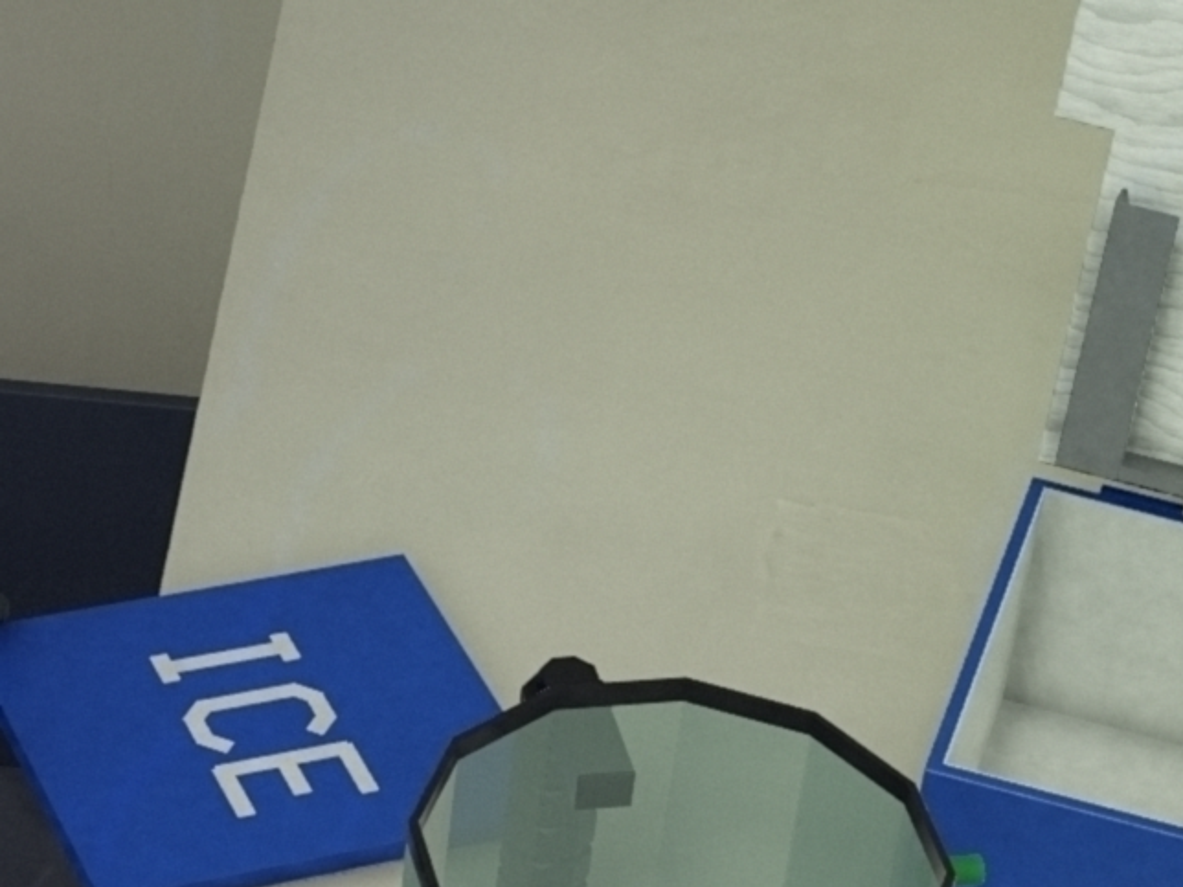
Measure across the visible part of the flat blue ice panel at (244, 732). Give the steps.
Actual size ≈ 11.3 cm
Endpoints: (25, 776), (486, 684)
Size in the image = √((486 − 25)² + (776 − 684)²) = 470 px
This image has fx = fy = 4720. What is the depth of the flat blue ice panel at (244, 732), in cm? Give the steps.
Depth = focal length × actual size / size in the image = 4720 × 11.3 / 470 = 113.5 cm
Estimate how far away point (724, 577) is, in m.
1.171
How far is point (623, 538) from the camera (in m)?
1.179
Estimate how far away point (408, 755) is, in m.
1.092
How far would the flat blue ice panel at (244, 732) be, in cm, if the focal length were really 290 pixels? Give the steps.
Depth = focal length × actual size / size in the image = 290 × 11.3 / 470 = 7.0 cm
